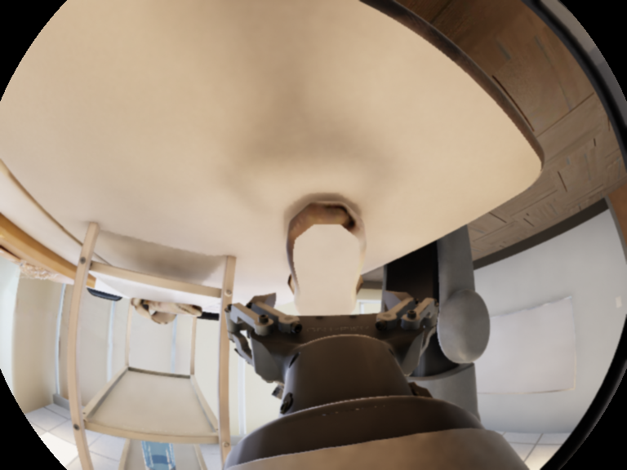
fingertip-to-off-white shelf rack at x=184, y=410 lateral offset: Left 293mm.
fingertip-to-pixel x=471, y=274 lateral offset: Right 326mm.
fingertip-to-slipper at x=339, y=248 lateral offset: Right 11mm.
fingertip-to-pixel x=266, y=255 lateral offset: Left 93mm.
fingertip-to-pixel x=434, y=365 lateral offset: Right 213mm.
